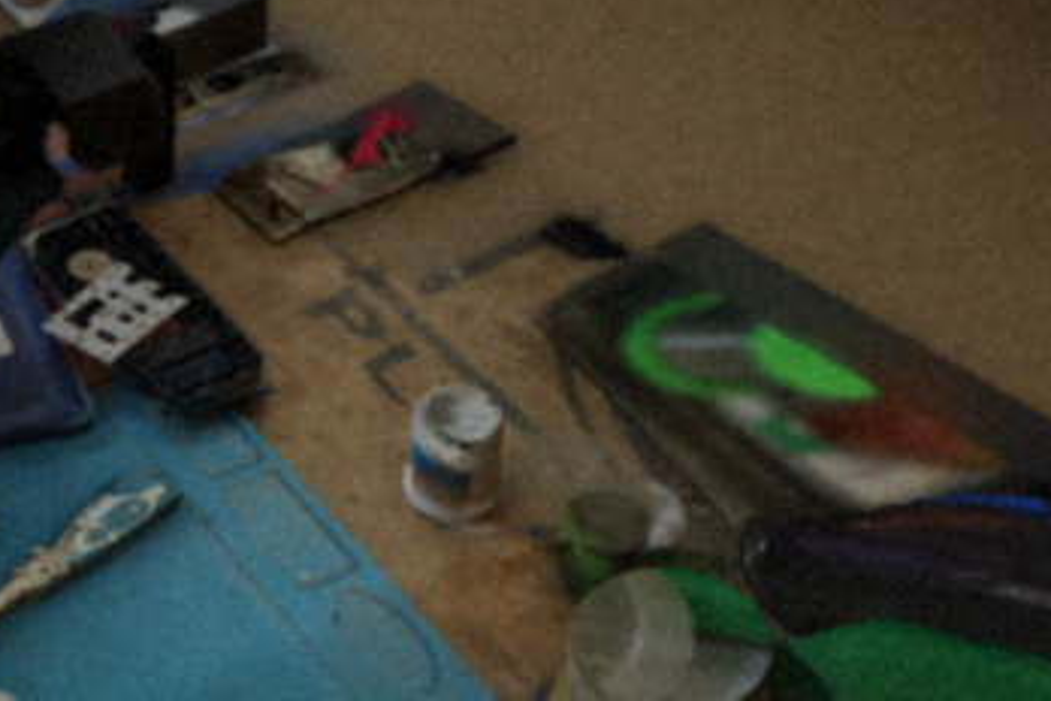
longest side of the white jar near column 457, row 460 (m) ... 0.05
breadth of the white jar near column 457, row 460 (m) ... 0.03
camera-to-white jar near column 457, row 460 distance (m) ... 1.68
